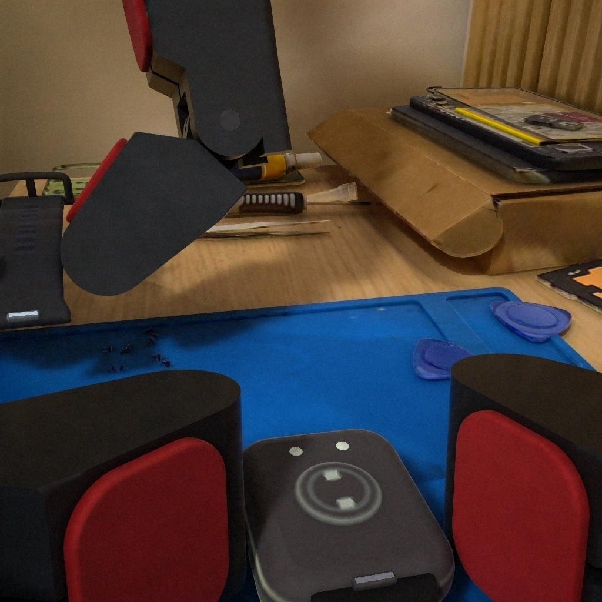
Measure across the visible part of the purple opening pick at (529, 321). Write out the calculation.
Actual size ≈ 2.6 cm
Edge pixels: (495, 316), (567, 328)
Apparent size = √((567 − 495)² + (328 − 316)²) = 73 px
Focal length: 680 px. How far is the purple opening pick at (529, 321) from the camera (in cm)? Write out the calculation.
Depth = focal length × actual size / apparent size = 680 × 2.6 / 73 = 24.2 cm
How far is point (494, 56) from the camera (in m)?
0.52
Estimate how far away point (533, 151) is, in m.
0.31
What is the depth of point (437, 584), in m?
0.12
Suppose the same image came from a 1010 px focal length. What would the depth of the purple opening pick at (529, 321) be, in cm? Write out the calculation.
Depth = focal length × actual size / apparent size = 1010 × 2.6 / 73 = 36.0 cm
